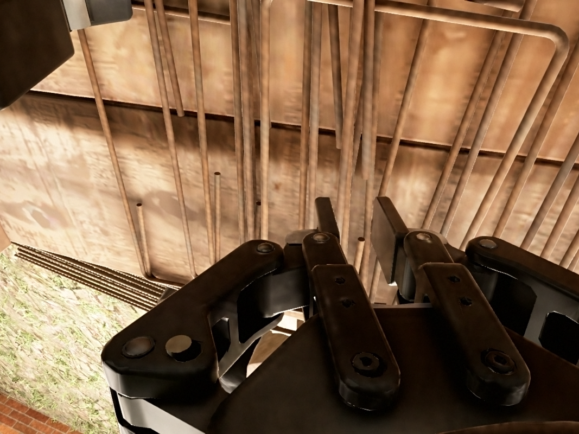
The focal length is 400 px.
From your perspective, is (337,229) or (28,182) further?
(28,182)

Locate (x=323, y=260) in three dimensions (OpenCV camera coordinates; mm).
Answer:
(10, 12, 114)

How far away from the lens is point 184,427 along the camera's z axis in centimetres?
7.8

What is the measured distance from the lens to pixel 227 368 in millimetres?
110

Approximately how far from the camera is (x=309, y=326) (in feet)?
0.302

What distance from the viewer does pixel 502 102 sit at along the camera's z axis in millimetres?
167

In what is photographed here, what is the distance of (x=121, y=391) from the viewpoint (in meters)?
0.082

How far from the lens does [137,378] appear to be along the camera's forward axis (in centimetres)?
7.9

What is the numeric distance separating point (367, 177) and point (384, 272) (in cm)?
4.3

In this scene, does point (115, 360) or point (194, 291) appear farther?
point (194, 291)

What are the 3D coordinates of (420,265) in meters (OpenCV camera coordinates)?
(0.037, 0.014, 0.112)

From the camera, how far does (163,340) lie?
8.5 centimetres

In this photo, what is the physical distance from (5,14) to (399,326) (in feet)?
0.463

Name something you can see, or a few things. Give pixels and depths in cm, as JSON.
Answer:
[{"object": "rusty stirrup", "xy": [367, 110], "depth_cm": 15.2}]

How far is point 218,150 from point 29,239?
25.3 cm

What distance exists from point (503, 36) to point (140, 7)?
16.7 centimetres

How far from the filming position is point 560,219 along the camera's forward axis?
16.7 cm
